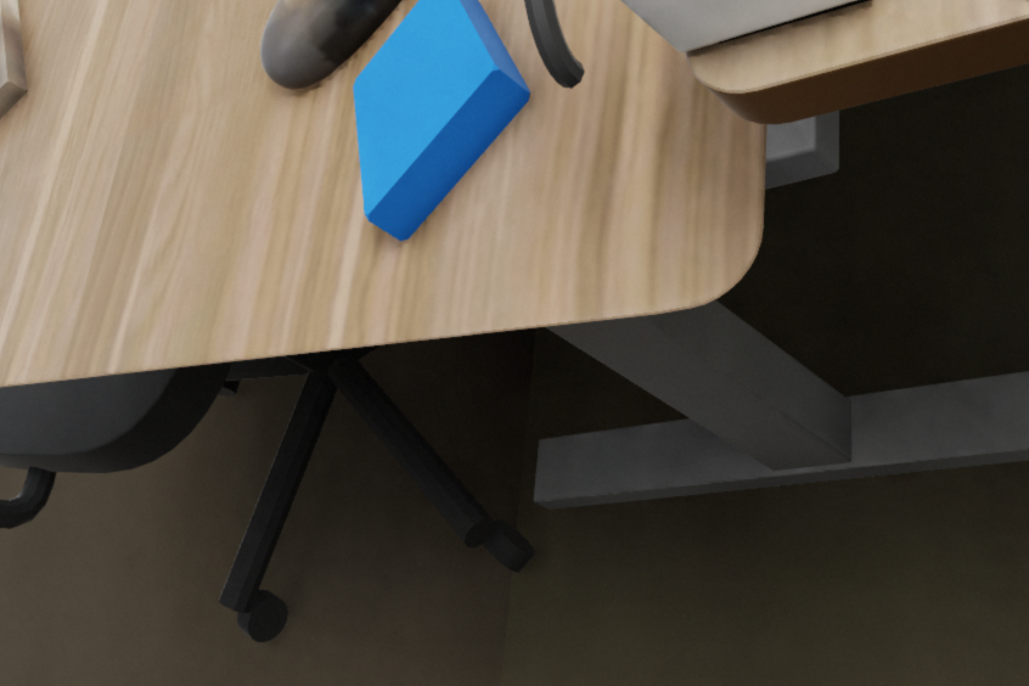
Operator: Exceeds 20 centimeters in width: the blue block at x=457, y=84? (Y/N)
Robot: N.
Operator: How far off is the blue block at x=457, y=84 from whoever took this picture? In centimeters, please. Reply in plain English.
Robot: The depth is 71.8 centimeters.
